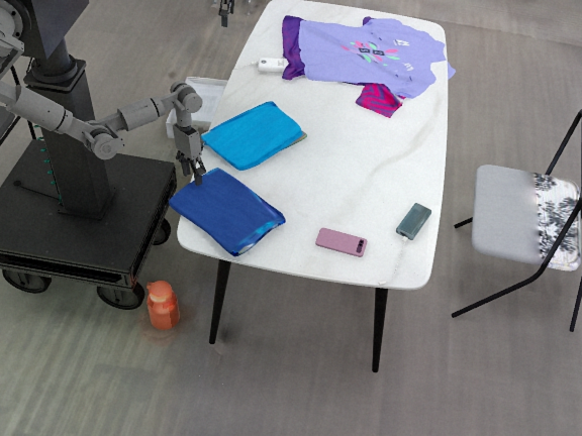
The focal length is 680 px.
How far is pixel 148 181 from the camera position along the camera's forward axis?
2728 millimetres

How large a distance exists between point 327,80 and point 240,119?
1.520ft

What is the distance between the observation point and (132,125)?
196.2cm

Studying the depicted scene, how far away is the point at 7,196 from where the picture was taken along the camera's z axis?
2636 millimetres

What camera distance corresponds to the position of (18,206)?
2604 mm

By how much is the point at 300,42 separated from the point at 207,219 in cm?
108.9

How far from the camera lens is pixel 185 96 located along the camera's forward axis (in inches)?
78.66

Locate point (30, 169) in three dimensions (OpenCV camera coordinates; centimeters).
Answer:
(-103.5, -19.5, 274.0)

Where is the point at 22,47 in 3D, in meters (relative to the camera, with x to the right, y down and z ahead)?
(-0.637, -0.405, 1.636)

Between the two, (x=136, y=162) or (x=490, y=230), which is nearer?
(x=490, y=230)

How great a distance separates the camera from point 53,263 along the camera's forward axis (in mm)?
2552

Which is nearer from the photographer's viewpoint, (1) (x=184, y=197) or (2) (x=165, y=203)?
(1) (x=184, y=197)

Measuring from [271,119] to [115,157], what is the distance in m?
0.721

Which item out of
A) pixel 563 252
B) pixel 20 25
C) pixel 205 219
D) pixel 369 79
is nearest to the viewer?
pixel 20 25

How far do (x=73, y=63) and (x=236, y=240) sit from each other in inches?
30.34

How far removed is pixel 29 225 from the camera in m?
2.544

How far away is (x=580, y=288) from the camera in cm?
263.9

